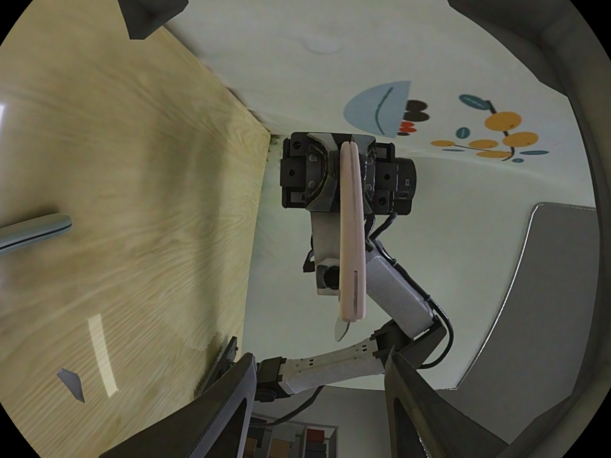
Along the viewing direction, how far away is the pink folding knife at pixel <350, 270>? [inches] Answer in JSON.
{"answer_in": 3.2}
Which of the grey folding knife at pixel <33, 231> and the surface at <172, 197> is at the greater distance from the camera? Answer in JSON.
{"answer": "surface at <172, 197>"}
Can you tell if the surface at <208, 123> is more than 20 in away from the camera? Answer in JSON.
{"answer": false}
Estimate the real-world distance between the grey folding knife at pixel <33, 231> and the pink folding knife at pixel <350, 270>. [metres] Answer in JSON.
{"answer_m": 0.147}
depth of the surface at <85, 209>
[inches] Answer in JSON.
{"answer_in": 4.4}
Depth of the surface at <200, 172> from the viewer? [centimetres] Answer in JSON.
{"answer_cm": 27.3}
